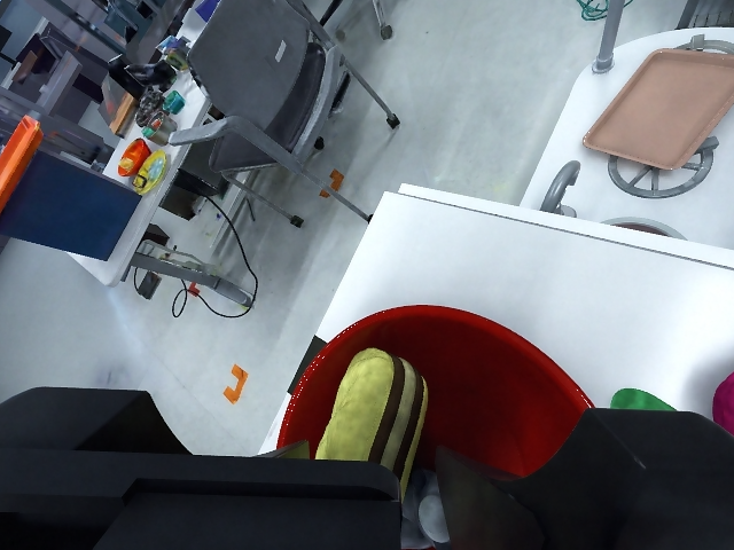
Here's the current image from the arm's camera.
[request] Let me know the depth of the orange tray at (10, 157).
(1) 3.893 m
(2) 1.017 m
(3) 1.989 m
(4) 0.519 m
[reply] 2
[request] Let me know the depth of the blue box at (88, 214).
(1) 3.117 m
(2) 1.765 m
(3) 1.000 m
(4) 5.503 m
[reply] 3
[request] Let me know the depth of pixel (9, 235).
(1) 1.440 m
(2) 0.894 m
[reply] 2
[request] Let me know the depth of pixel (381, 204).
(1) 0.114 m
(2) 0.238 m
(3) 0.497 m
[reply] 2
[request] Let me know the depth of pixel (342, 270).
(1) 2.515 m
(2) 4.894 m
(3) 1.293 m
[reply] 3
